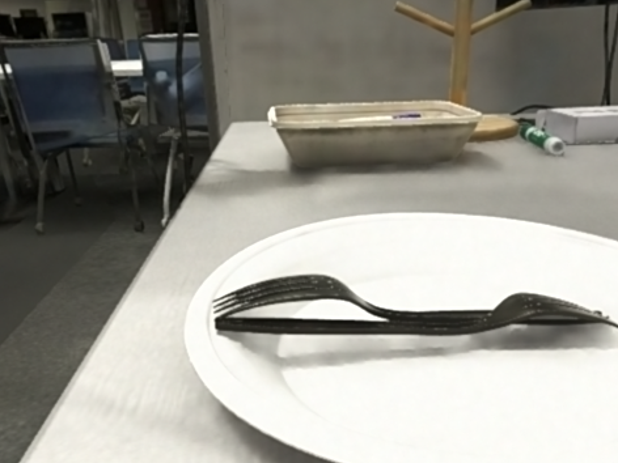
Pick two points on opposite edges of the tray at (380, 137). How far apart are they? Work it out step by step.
Real size ≈ 19.9 cm
Opposite edges: (279, 137), (473, 131)
Apparent size = √((473 − 279)² + (137 − 131)²) = 194 px
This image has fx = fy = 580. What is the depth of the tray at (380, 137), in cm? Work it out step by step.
Distance = focal length × real size ÷ apparent size = 580 × 19.9 ÷ 194 = 59.5 cm
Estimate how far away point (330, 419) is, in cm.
20.7
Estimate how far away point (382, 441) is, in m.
0.162
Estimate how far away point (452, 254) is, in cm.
32.7
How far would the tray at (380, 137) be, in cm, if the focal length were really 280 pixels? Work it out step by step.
Distance = focal length × real size ÷ apparent size = 280 × 19.9 ÷ 194 = 28.7 cm
